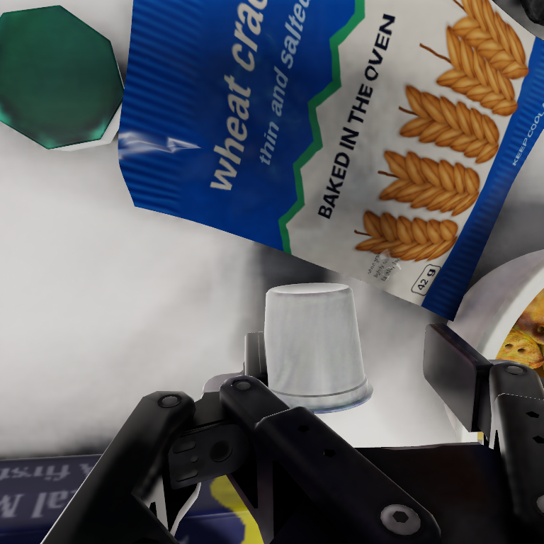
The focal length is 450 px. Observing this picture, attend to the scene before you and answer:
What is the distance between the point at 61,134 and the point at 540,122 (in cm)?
19.5

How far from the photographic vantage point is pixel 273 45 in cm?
15.3

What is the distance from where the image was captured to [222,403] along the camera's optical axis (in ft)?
0.376

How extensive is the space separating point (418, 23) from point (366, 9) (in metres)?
0.022

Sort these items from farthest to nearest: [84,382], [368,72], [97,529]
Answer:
[84,382]
[368,72]
[97,529]

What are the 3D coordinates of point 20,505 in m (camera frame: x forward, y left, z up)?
(0.168, 0.095, -0.088)

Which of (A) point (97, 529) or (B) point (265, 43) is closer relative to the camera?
(A) point (97, 529)

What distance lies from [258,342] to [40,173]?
0.107m

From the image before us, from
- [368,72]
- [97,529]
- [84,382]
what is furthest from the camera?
[84,382]

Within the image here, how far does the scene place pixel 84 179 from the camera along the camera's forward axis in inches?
6.93

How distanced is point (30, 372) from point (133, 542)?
0.464ft

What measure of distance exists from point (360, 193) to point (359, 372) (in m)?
0.072

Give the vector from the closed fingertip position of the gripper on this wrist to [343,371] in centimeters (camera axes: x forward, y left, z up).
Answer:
(0.5, -0.2, -1.1)

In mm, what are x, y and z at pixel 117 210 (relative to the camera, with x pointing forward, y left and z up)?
(182, 63, 25)

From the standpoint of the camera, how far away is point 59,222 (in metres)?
0.177

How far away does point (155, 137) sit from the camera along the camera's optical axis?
12.8cm

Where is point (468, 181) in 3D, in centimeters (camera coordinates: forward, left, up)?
(18.6, -8.2, 3.8)

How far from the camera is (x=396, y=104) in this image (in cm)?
17.6

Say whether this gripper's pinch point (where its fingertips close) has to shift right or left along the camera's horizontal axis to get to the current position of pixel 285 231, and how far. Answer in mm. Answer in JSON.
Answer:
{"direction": "left", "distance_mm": 22}

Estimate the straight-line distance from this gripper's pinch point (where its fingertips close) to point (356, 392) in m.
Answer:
0.022

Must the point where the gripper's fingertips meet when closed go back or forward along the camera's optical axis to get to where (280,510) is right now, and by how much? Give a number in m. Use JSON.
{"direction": "back", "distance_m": 0.074}

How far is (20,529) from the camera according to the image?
0.519 ft

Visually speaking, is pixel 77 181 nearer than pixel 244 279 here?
Yes

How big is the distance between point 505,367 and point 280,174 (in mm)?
95

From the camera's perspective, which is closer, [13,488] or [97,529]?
[97,529]

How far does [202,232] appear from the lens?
0.632 ft

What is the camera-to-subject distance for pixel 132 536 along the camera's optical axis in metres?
0.071
